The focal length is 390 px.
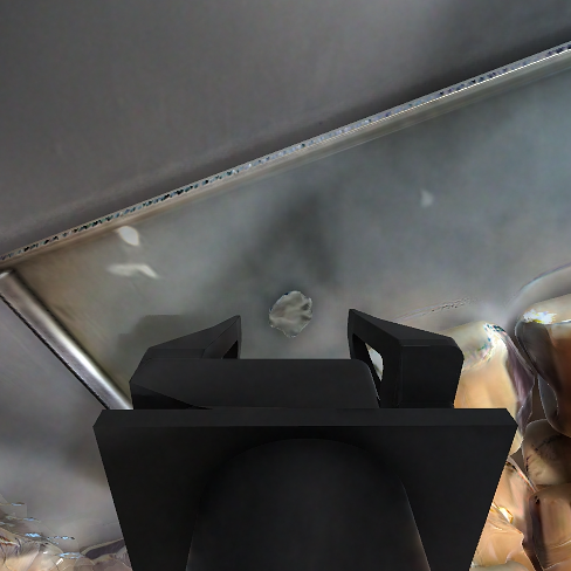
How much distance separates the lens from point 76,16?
5.53 inches

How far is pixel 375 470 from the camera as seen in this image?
0.09 metres

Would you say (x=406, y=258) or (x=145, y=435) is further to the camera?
(x=406, y=258)

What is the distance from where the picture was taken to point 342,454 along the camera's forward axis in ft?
0.31

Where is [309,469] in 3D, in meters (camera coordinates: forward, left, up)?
(0.088, -0.005, -0.041)

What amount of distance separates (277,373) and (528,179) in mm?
144

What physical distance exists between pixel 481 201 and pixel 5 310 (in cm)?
25.0

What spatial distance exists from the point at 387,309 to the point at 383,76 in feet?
0.37

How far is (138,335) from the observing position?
0.734 ft

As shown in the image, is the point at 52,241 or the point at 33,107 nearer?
the point at 33,107

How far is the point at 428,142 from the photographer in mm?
165

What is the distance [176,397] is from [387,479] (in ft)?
0.19

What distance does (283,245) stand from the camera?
19.2cm

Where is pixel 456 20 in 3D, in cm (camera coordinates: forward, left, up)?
(14.2, -6.2, 9.6)

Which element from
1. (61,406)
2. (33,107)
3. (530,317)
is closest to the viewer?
(33,107)

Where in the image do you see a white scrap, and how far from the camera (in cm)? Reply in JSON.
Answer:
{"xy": [291, 318], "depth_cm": 21.2}

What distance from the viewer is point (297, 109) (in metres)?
0.16

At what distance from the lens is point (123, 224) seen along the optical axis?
7.16 inches
